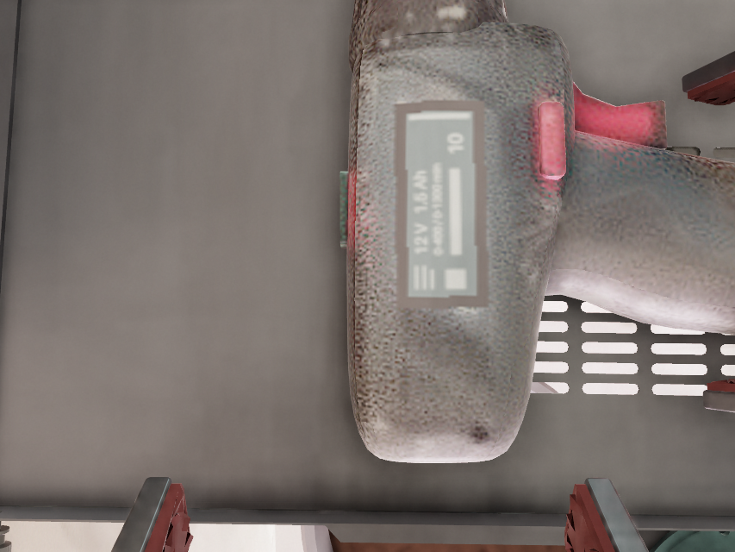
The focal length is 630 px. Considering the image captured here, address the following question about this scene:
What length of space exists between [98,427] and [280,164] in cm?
11.0

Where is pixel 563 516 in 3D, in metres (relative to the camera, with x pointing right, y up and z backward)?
(0.066, -0.080, -0.210)

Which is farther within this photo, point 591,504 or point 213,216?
point 213,216

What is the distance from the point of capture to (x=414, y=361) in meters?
0.16

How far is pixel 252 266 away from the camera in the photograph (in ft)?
0.72

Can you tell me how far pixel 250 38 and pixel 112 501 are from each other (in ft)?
0.55

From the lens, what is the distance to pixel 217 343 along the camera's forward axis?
217mm

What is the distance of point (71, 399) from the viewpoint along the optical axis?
21.4 centimetres

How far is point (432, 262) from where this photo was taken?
16.5cm

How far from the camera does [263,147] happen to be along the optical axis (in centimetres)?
22.3

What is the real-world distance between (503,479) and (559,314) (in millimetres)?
60

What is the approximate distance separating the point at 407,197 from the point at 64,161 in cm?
13.1

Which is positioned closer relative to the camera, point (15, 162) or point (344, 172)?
point (344, 172)

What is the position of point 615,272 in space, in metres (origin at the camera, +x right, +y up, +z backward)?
(0.070, 0.001, -0.177)

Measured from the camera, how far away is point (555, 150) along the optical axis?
0.554 ft

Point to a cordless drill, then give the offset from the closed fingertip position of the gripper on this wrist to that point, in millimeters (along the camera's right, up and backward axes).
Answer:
[433,369], offset (15, 25, -31)

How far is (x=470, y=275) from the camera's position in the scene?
0.17 meters
